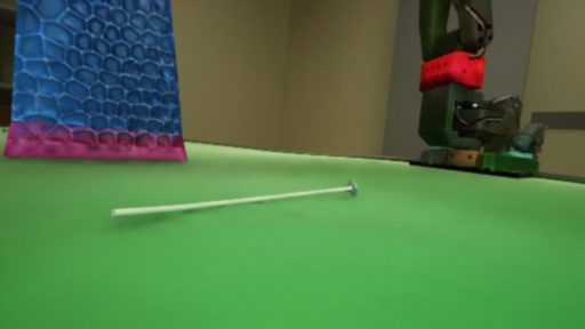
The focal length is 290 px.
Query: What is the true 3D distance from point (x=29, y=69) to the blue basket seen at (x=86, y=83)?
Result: Roughly 3.3 centimetres.
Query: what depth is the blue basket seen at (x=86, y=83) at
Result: It's 22.2 centimetres away.
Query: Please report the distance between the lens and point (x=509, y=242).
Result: 10.3 centimetres, roughly.
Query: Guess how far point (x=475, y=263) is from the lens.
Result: About 8.1 centimetres from the camera.
